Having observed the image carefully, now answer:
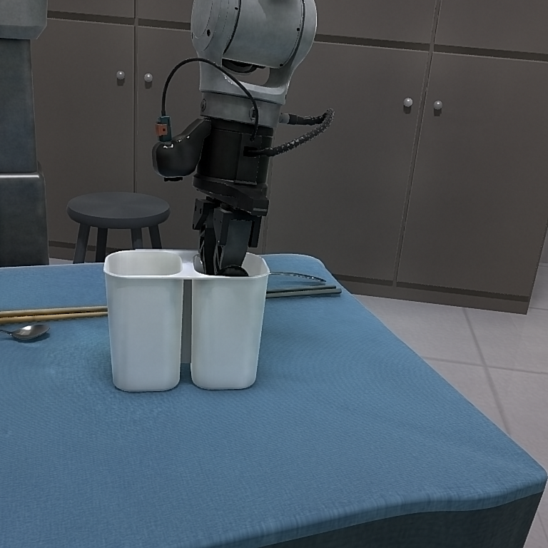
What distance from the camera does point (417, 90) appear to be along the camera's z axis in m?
2.03

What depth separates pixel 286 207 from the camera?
2213 mm

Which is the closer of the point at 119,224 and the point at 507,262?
the point at 119,224

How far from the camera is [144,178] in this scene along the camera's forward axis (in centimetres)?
223.6

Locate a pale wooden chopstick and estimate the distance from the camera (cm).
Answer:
(25, 313), 78.0 cm

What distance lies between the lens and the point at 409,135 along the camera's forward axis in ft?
6.83

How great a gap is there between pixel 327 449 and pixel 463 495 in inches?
4.75

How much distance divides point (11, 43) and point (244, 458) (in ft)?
2.42

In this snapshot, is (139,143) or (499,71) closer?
(499,71)

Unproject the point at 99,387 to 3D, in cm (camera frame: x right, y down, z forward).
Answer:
(-17.4, 11.4, 64.9)

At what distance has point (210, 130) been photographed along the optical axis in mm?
599

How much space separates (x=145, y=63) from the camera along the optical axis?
6.893 feet

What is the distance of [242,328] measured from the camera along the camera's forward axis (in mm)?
638

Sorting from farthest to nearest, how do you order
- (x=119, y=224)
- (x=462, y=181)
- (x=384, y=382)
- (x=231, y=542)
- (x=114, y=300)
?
(x=462, y=181)
(x=119, y=224)
(x=384, y=382)
(x=114, y=300)
(x=231, y=542)

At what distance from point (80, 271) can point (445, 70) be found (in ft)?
4.85

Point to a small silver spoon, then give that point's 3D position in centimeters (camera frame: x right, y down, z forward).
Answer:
(33, 330), at (-27.4, 6.5, 74.2)

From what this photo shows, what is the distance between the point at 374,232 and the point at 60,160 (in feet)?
3.65

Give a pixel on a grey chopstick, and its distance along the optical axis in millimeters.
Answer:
[311,293], 904 millimeters

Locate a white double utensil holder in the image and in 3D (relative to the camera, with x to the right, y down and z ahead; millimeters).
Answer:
(153, 295), at (-113, 20, 609)

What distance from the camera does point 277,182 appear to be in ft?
7.17

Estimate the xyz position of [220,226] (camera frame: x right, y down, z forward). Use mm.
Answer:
(-50, -44, 602)
